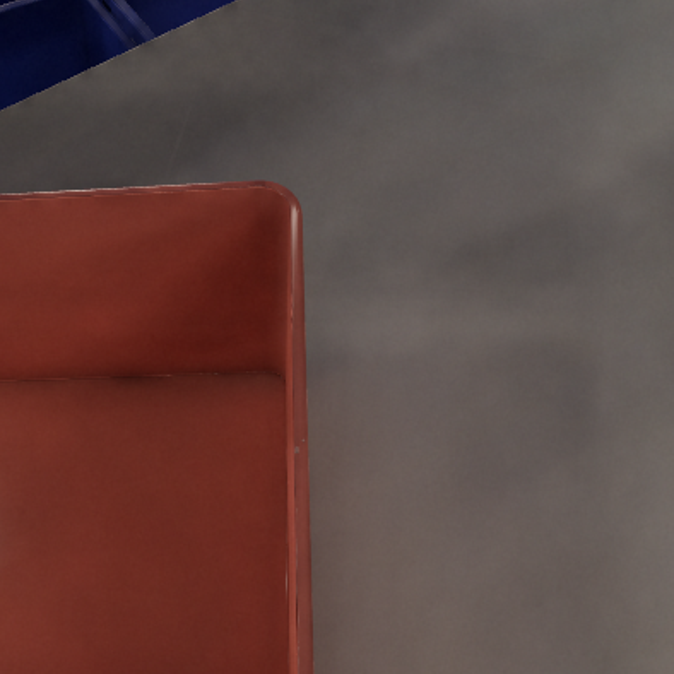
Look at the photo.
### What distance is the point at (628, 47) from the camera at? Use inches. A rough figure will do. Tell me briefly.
That's 14 inches.

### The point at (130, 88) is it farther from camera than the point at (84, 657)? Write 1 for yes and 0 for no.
1

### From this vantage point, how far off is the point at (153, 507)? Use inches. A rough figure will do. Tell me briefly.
Close to 10 inches.

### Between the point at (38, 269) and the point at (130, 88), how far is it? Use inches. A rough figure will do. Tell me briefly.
Around 6 inches.

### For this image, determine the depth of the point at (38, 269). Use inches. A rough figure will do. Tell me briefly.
9 inches or so.

